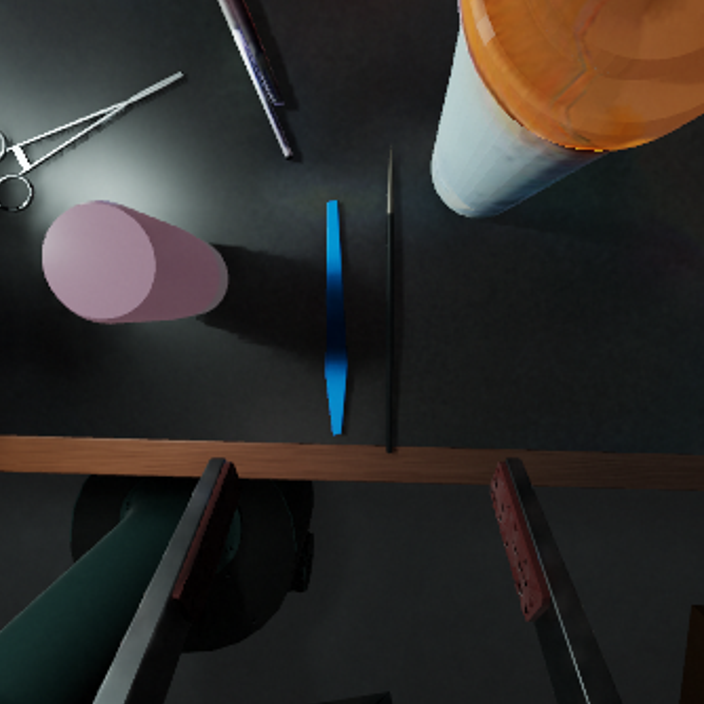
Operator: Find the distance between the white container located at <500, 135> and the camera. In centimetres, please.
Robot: That's 10.5 centimetres.
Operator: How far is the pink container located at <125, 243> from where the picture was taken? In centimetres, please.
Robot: Roughly 14.7 centimetres from the viewpoint.
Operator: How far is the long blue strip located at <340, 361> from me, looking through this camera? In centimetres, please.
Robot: It's about 21.7 centimetres away.
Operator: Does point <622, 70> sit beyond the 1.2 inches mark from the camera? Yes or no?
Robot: yes
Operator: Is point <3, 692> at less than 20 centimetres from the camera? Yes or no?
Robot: no
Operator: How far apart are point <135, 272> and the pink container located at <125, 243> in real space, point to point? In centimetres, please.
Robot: The distance is about 1.2 centimetres.
